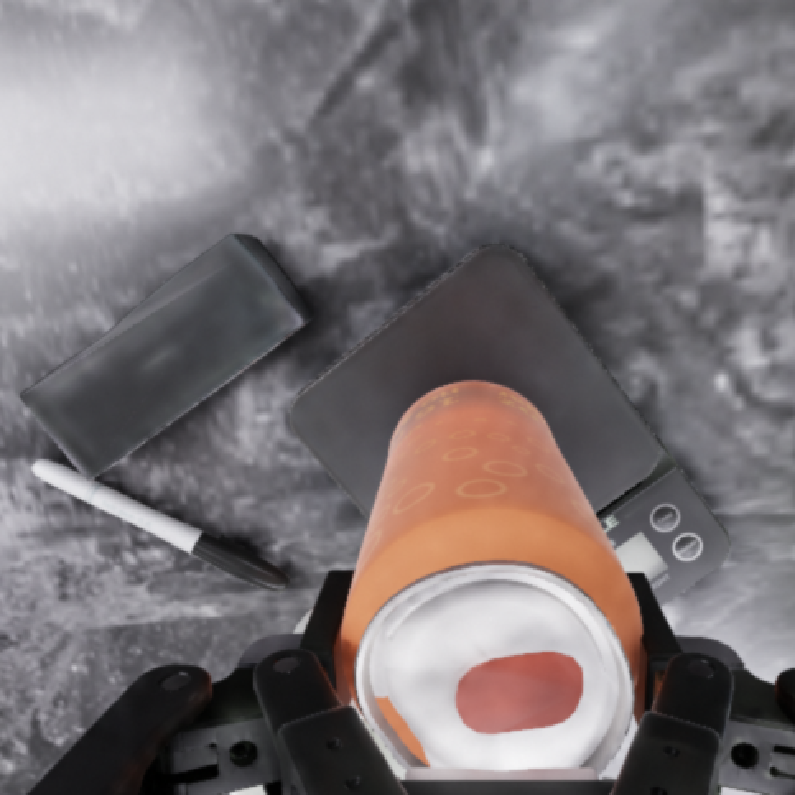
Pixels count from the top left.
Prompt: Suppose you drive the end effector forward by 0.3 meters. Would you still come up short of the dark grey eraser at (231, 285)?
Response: Nope.

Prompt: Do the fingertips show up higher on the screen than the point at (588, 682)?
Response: Yep.

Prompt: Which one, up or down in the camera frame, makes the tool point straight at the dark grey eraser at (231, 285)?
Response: Up.

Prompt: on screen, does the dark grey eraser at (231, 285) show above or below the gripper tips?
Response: Above.

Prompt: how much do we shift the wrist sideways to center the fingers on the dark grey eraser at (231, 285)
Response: 0.104 meters to the left.

